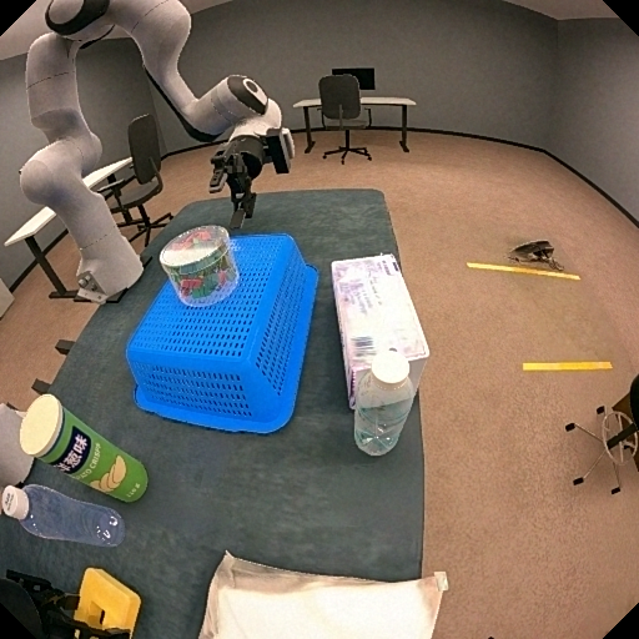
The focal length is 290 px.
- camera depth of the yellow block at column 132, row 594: 16.7 centimeters
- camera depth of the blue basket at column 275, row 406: 36.0 centimeters
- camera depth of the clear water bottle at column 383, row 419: 23.5 centimeters
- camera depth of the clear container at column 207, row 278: 34.7 centimeters
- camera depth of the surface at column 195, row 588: 21.4 centimeters
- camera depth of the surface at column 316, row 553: 24.8 centimeters
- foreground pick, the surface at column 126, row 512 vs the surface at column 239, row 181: the surface at column 126, row 512
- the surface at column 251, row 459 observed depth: 33.1 centimeters
